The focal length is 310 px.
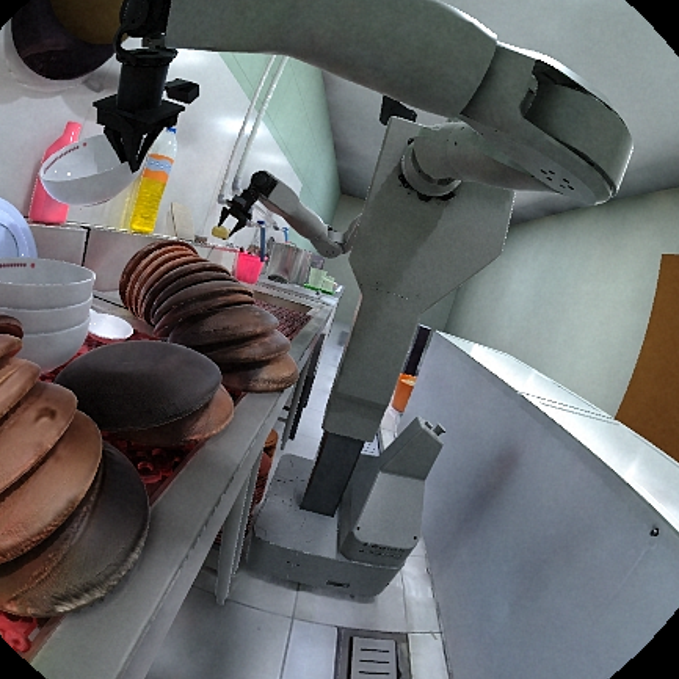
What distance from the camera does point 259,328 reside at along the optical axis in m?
0.415

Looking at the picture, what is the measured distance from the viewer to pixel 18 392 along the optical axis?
10.0 cm

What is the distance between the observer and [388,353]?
77.8 centimetres

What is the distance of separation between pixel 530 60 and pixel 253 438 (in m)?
0.428

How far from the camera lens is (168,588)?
0.376 feet

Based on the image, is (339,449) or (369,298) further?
(339,449)

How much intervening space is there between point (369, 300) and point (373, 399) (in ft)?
0.858

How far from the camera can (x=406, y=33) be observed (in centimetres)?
13.2

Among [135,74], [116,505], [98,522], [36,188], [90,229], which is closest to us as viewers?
[98,522]

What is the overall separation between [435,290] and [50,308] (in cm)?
75.3

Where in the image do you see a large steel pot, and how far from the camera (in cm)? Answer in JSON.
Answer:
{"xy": [284, 261], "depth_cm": 197.1}

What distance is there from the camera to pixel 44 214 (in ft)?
1.208

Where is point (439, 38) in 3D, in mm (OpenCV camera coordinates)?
(72, -205, 130)

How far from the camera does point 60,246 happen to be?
43.9 cm

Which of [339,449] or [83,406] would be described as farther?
[339,449]

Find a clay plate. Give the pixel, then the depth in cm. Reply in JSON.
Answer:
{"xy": [110, 386], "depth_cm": 21.9}

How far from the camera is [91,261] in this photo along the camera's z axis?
21.68 inches

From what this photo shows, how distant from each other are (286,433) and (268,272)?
1080 millimetres

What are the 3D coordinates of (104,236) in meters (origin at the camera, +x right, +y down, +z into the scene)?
(-0.571, -0.250, 0.564)
